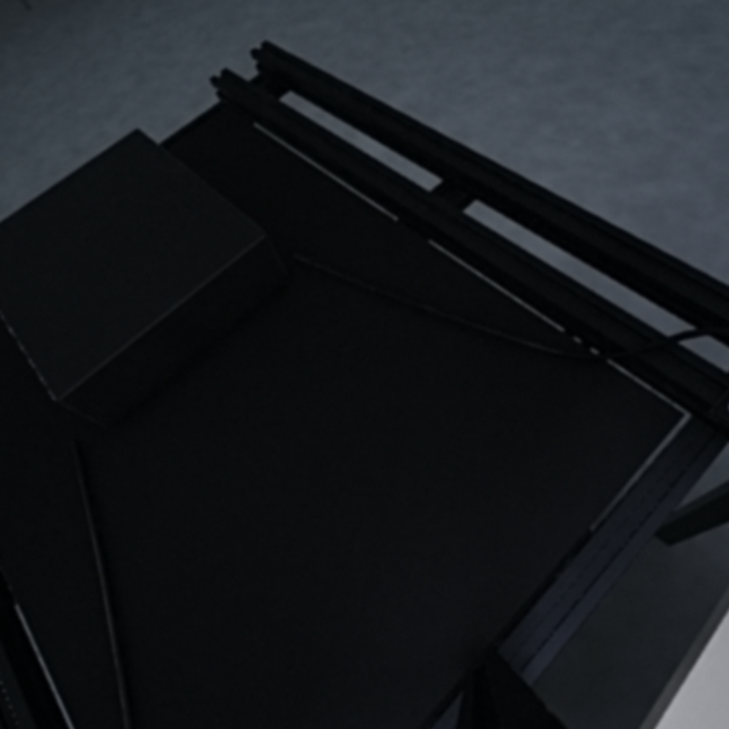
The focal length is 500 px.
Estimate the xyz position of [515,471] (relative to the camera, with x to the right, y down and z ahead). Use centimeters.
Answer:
(12.0, 8.4, 39.3)

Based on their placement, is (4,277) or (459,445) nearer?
(459,445)

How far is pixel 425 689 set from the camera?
1.114 feet

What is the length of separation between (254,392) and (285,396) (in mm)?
31

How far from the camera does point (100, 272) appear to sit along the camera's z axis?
1.594 ft

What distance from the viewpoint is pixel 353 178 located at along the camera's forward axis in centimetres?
55.8

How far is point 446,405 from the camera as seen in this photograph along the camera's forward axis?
0.429m

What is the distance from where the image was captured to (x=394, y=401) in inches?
17.37

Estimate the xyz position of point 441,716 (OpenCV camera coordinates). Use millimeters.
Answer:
(52, 236, 336)

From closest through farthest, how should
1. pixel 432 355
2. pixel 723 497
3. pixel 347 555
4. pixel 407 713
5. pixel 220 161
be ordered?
pixel 407 713, pixel 347 555, pixel 432 355, pixel 220 161, pixel 723 497

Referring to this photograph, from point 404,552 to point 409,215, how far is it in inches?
13.29

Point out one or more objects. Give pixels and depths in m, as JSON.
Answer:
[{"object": "box", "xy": [137, 217], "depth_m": 0.513}]

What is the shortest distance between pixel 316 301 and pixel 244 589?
0.880ft

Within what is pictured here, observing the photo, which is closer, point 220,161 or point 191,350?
point 191,350

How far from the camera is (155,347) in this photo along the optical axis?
0.461 metres

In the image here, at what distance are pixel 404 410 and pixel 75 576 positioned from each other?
12.05 inches

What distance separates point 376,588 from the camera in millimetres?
375

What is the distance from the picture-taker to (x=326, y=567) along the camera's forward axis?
389 mm
